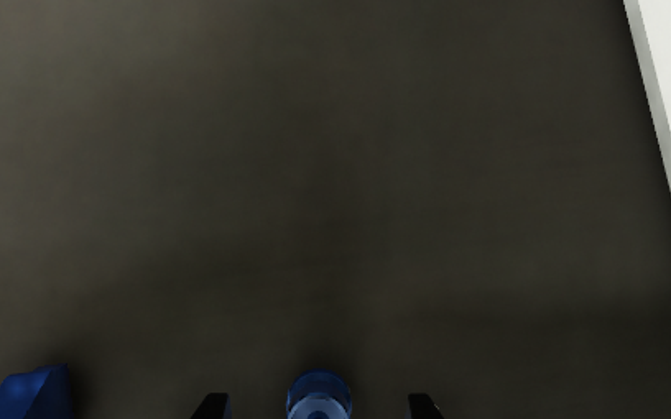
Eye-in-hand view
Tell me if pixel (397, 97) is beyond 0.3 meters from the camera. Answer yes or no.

No

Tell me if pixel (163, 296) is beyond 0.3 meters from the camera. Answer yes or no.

No

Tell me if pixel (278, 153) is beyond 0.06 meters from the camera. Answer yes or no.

Yes

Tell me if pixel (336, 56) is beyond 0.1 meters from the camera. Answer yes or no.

Yes

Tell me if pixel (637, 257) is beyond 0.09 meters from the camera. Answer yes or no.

Yes

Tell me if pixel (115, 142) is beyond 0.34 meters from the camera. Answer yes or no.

No

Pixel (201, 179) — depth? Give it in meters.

0.143 meters

